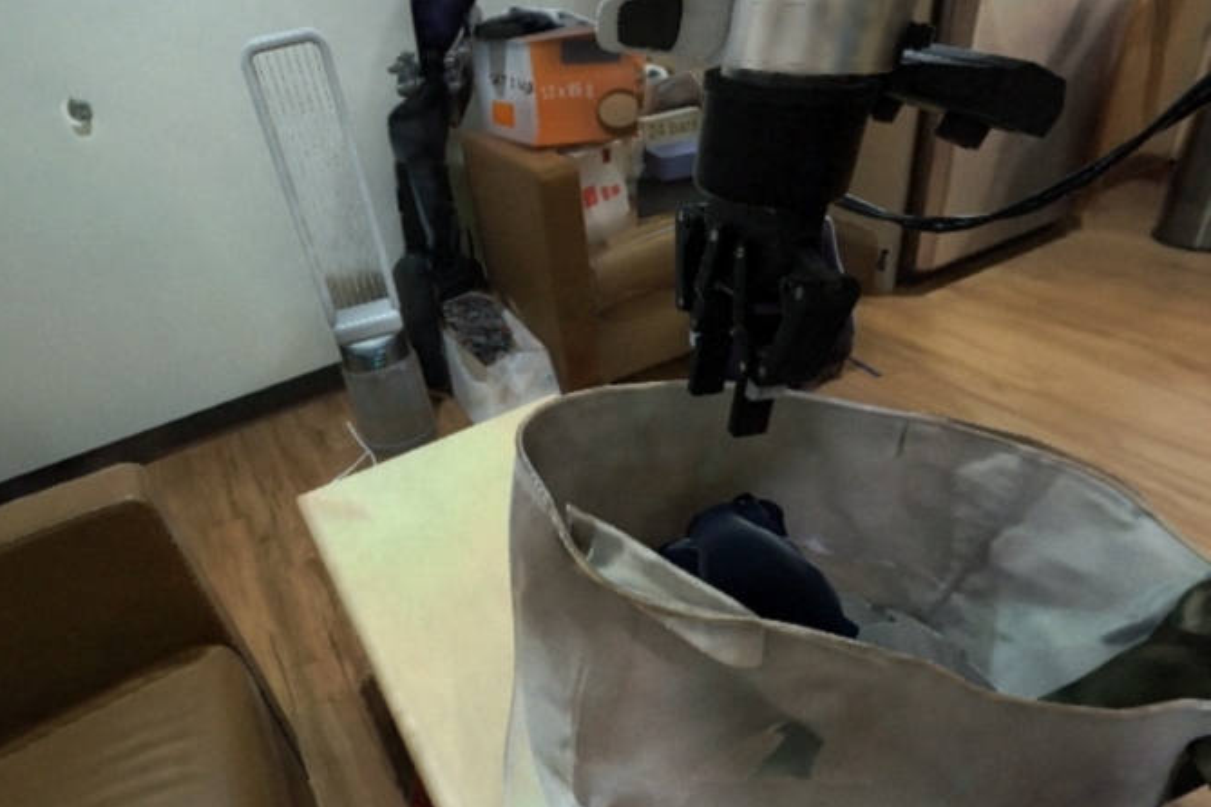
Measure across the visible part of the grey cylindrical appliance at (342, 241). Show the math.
Actual size ≈ 19.2 cm
Opposite edges: (304, 254), (379, 229)
Apparent size = √((379 - 304)² + (254 - 229)²) = 79 px
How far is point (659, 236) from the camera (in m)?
1.94
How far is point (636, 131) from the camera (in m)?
1.77
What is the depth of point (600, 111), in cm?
176.6
